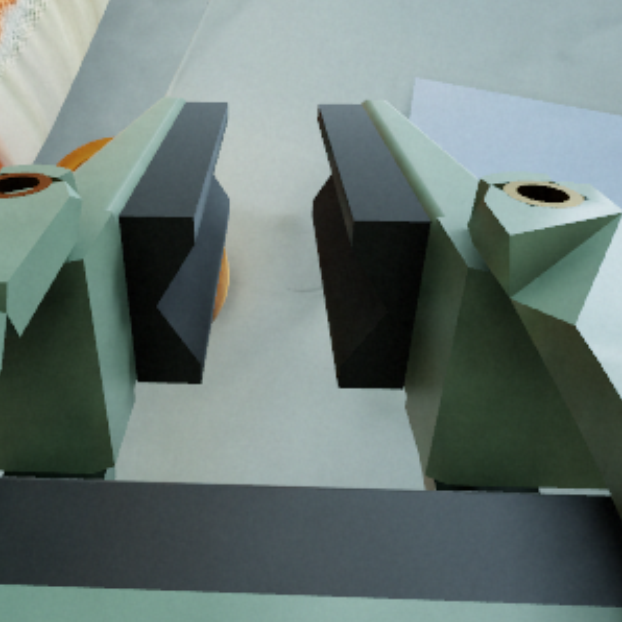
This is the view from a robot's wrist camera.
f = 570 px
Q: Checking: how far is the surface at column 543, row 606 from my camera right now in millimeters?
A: roughly 24 mm
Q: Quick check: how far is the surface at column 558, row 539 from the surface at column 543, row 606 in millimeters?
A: roughly 3 mm
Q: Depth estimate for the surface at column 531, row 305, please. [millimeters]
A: roughly 38 mm
